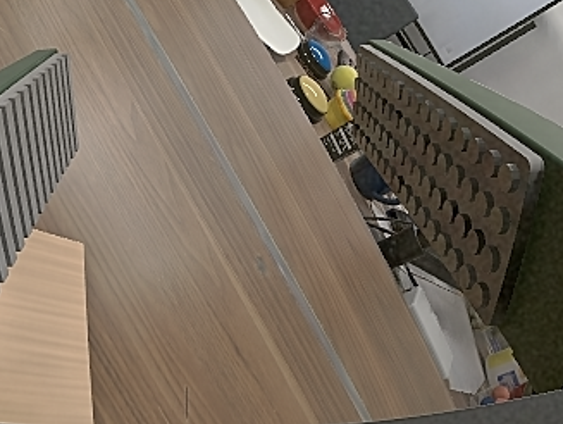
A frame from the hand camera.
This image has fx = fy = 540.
How much distance separates the camera from the spot at pixel (162, 35)? Reply in plain English.

20.0 inches.

Which one's nearer, the spot at pixel (353, 309) or the spot at pixel (296, 414)? Reply in plain English.

The spot at pixel (296, 414) is closer.

Is the spot at pixel (90, 114) less than 30 inches from the camera?

Yes.

What's the distance to the spot at pixel (446, 240) from the camera position? Reply in plain English.

Looks like 2.9 inches.

Distance between the spot at pixel (90, 114) and the spot at pixel (209, 92) please
Reply in plain English.

I'd say 7.2 inches.

What's the distance from my viewpoint to the spot at pixel (209, 92)? Reply in plain English.

Depth: 21.0 inches.

